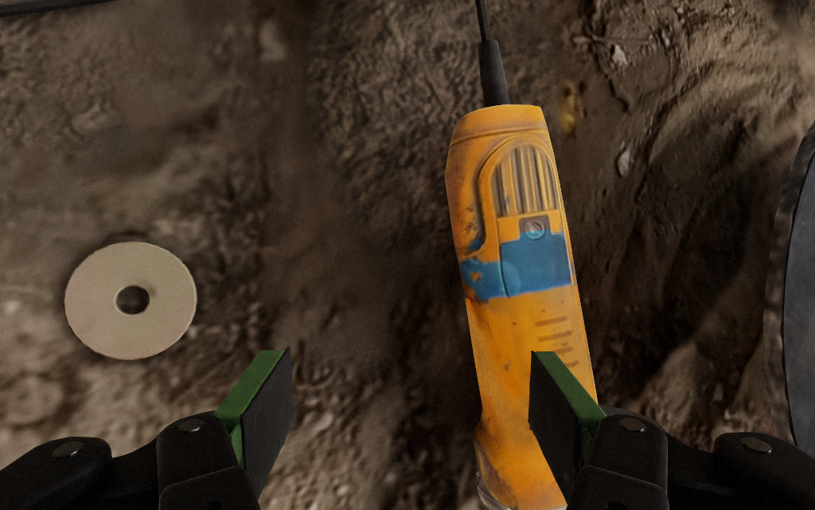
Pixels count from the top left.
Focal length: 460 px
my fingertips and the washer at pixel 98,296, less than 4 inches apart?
no
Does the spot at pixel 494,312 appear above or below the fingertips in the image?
above
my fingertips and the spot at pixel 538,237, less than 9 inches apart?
yes
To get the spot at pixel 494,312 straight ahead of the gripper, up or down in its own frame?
down
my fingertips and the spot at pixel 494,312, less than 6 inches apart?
yes
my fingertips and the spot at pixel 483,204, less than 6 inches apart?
yes
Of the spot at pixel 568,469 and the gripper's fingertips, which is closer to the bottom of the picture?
the spot at pixel 568,469
